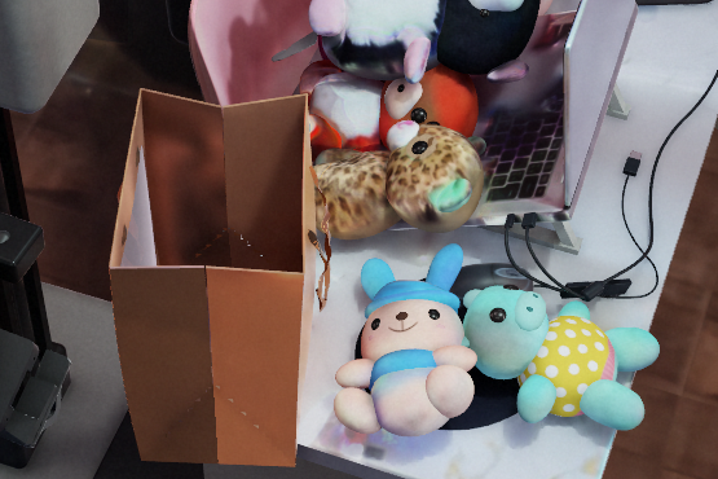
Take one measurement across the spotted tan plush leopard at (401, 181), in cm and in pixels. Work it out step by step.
Actual size ≈ 10.2 cm
Edge pixels: (397, 123), (404, 221)
Size in pixels = sqrt((404 - 397)^2 + (221 - 123)^2) = 98 px
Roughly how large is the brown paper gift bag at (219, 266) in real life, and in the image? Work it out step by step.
Actual size ≈ 35.0 cm
Edge pixels: (213, 463), (224, 106)
Size in pixels = sqrt((224 - 213)^2 + (463 - 106)^2) = 357 px
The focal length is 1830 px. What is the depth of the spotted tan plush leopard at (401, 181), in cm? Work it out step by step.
Distance = focal length * actual size / size in pixels = 1830 * 10.2 / 98 = 190.5 cm
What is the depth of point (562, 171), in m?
1.880
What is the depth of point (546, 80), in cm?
200.4
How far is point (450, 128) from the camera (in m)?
1.939
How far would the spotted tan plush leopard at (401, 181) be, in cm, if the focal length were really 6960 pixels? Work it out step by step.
Distance = focal length * actual size / size in pixels = 6960 * 10.2 / 98 = 724.4 cm
